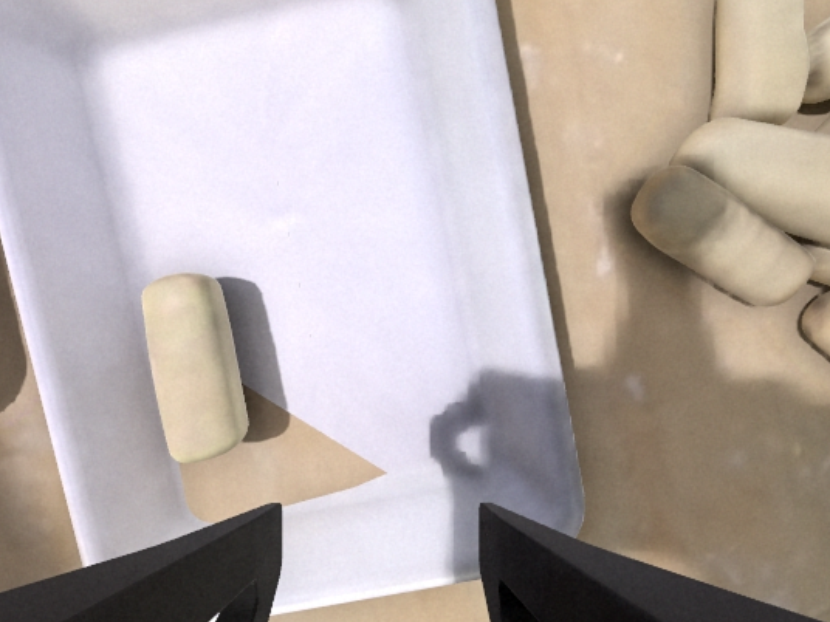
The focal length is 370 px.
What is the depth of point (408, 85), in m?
0.143
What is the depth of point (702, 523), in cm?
15.1
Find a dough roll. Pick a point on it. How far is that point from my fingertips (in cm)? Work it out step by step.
Where the fingertips would meet: at (380, 533), depth ≈ 8.0 cm
Dough roll: at (685, 211), depth ≈ 12.7 cm
Ahead = object depth - fingertip depth = 12.7 - 8.0 = 4.7 cm
Right of the fingertips ≈ 10.2 cm
Down from the fingertips ≈ -7.9 cm
Distance = √(ahead² + right² + down²) = √(4.7² + 10.2² + (-7.9)²) = 13.7 cm
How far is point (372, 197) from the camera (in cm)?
14.6
